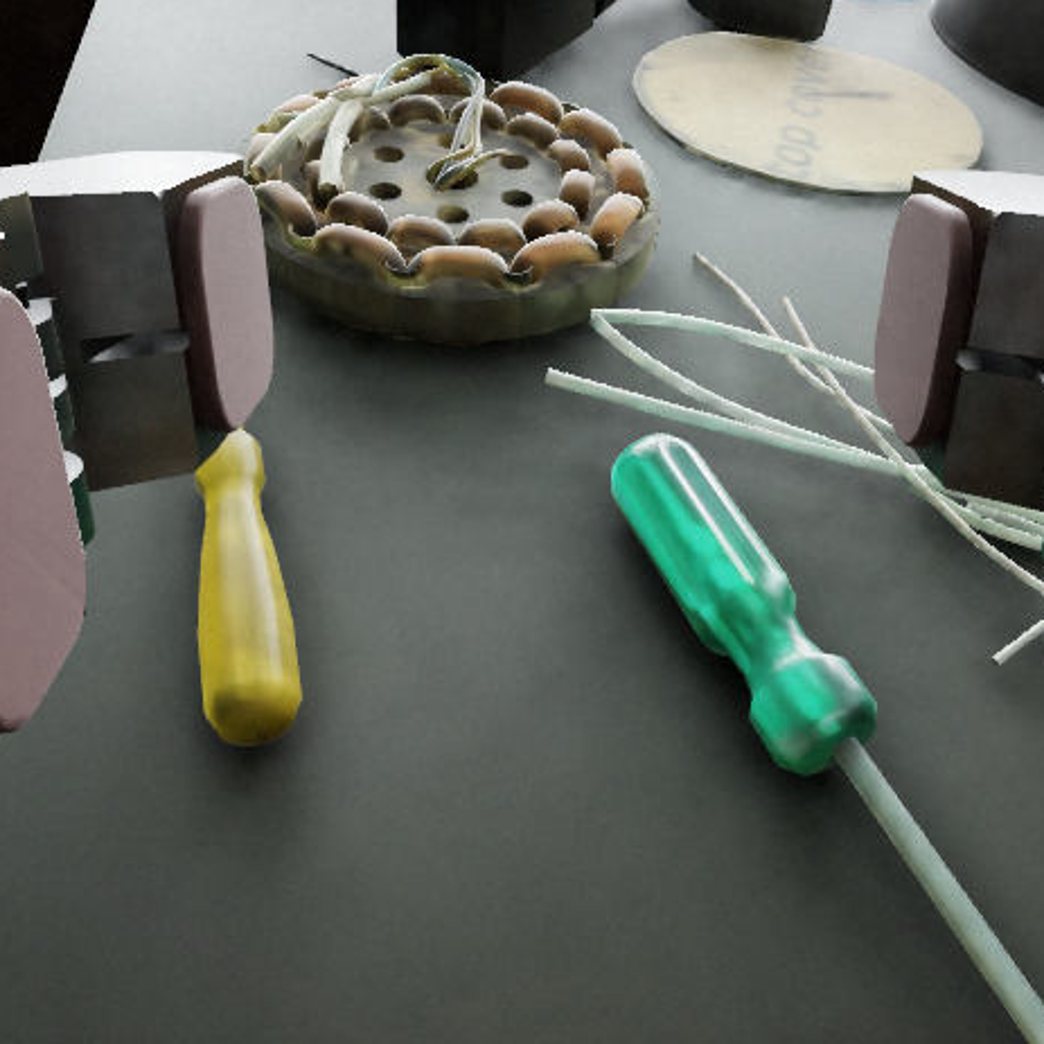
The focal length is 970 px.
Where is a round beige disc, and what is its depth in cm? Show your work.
Position in the image: (819, 116)
Opposite edges: (633, 79), (980, 152)
Size in the image = √((980 − 633)² + (152 − 79)²) = 355 px
True size ≈ 14.7 cm
Distance = focal length × true size / size in the image = 970 × 14.7 / 355 = 40.2 cm
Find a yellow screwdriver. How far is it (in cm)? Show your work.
Position in the image: (249, 580)
Opposite edges: (200, 590), (283, 583)
Size in the image = √((283 − 200)² + (590 − 583)²) = 83 px
True size ≈ 1.6 cm
Distance = focal length × true size / size in the image = 970 × 1.6 / 83 = 18.7 cm
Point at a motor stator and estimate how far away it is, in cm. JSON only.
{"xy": [476, 226], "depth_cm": 27.5}
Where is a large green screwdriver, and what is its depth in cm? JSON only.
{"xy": [794, 704], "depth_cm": 18.5}
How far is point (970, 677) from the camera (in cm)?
21.9
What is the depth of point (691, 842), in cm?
18.5
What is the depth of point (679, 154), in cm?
37.9
